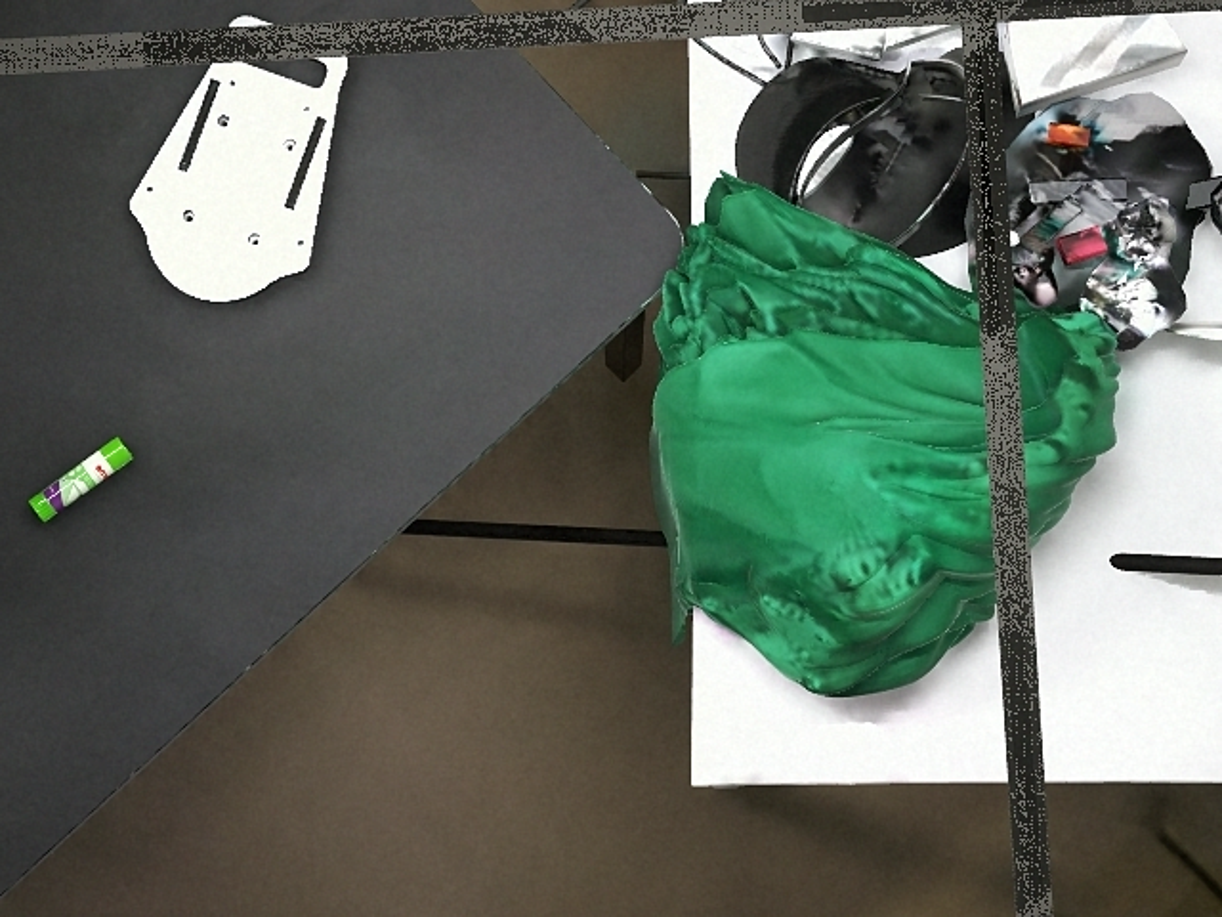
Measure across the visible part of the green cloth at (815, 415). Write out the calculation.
Real size ≈ 47.6 cm
Edges: (803, 208), (833, 697)
Apparent size = √((833 - 803)² + (697 - 208)²) = 490 px
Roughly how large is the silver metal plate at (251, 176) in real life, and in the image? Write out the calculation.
Real size ≈ 23.8 cm
Edges: (207, 301), (253, 67)
Apparent size = √((253 - 207)² + (301 - 67)²) = 238 px
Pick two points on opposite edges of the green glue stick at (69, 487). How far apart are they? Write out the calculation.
Real size ≈ 8.5 cm
Edges: (36, 511), (106, 461)
Apparent size = √((106 - 36)² + (511 - 461)²) = 86 px
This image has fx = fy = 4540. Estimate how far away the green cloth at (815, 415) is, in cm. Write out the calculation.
Depth = focal length · real size / apparent size = 4540 · 47.6 / 490 = 441.0 cm
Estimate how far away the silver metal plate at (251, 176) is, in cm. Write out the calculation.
Depth = focal length · real size / apparent size = 4540 · 23.8 / 238 = 454.0 cm
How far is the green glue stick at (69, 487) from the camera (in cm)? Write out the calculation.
Depth = focal length · real size / apparent size = 4540 · 8.5 / 86 = 448.7 cm
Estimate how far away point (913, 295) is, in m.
4.370
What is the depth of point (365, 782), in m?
5.119
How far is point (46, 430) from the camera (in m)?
4.467
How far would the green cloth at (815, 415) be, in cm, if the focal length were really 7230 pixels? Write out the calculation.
Depth = focal length · real size / apparent size = 7230 · 47.6 / 490 = 702.3 cm
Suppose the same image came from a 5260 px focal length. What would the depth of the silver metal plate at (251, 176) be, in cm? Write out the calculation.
Depth = focal length · real size / apparent size = 5260 · 23.8 / 238 = 526.0 cm
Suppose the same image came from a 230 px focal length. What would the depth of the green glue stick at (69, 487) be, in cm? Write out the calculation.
Depth = focal length · real size / apparent size = 230 · 8.5 / 86 = 22.7 cm
